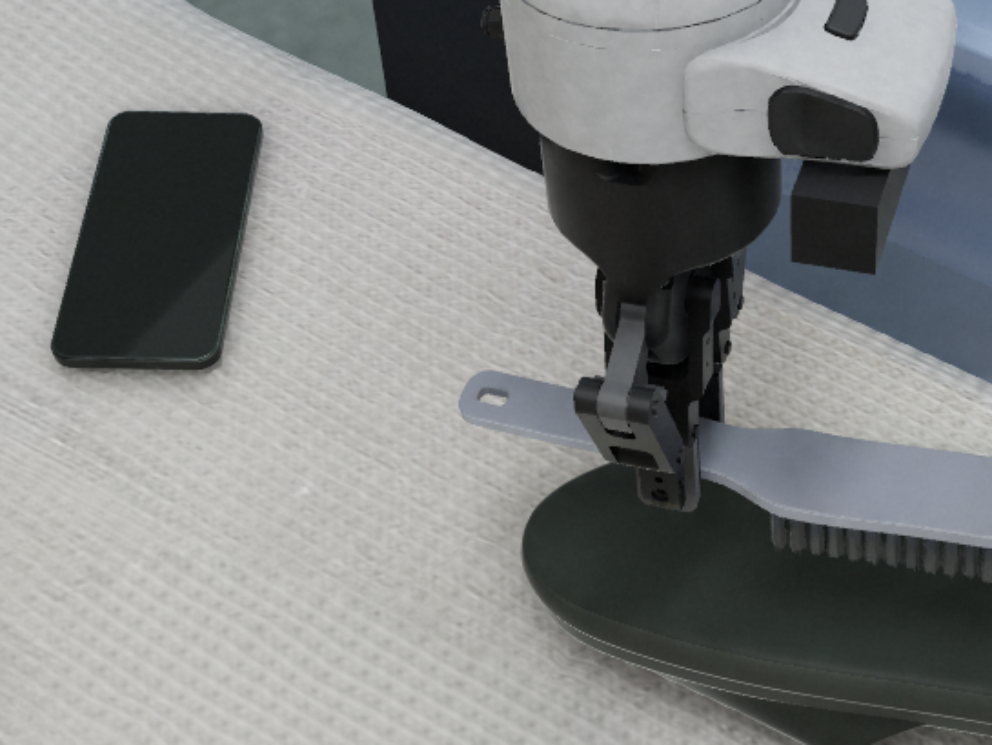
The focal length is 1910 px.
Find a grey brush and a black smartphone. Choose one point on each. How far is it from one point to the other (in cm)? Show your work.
Grey brush: at (809, 500), depth ≈ 67.2 cm
Black smartphone: at (141, 235), depth ≈ 89.6 cm
Gap across the image ≈ 32.4 cm
Depth gap = 89.6 - 67.2 = 22.4 cm
Distance = √(gap across the image² + depth gap²) = √(32.4² + 22.4²) = 39.4 cm
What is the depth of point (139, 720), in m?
0.761
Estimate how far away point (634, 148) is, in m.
0.542
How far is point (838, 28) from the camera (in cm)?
53.7
